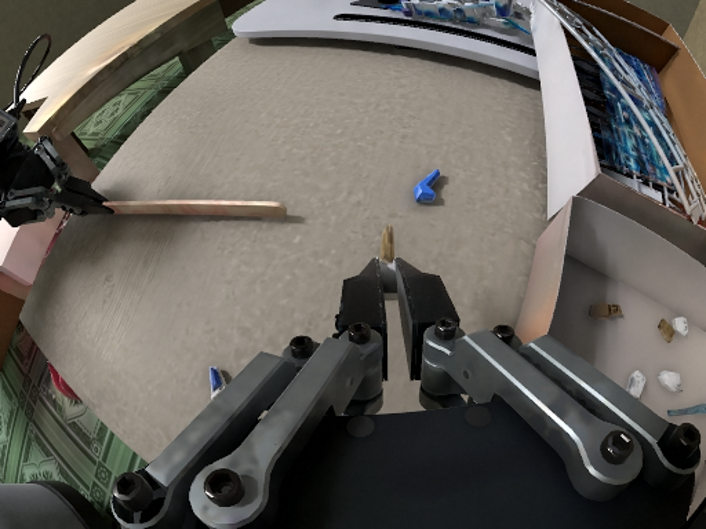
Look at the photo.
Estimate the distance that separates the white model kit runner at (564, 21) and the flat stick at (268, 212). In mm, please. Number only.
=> 251
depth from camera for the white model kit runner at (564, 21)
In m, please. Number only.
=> 0.137
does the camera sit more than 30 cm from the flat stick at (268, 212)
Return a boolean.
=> False
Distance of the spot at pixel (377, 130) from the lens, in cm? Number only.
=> 24.6
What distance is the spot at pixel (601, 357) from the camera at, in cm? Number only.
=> 15.1
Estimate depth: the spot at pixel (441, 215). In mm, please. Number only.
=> 206
